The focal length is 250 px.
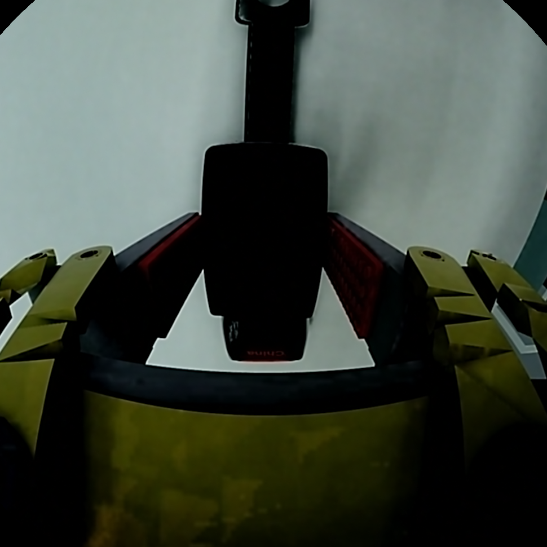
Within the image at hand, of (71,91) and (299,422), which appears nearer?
(299,422)

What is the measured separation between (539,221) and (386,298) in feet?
2.826

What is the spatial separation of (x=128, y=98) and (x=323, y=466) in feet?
0.474

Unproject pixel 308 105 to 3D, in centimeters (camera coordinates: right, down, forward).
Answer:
(1.7, -7.7, 9.4)

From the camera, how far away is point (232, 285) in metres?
0.099

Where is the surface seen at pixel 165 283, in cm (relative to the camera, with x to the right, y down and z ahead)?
(-2.8, 0.3, 6.0)

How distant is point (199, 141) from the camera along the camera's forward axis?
0.102 metres

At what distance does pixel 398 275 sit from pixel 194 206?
0.107 m

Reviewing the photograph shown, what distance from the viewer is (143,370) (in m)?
0.022

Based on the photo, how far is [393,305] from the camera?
0.046 meters

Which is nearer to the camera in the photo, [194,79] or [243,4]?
[243,4]

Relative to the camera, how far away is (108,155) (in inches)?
3.95

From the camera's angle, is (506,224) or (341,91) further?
(506,224)

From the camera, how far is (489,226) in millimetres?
128

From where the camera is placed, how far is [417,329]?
4.3 cm

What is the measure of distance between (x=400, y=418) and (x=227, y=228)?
8.1 cm

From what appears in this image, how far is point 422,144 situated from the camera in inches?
4.00

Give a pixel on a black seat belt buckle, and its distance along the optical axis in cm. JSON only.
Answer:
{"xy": [275, 255], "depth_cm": 9.2}
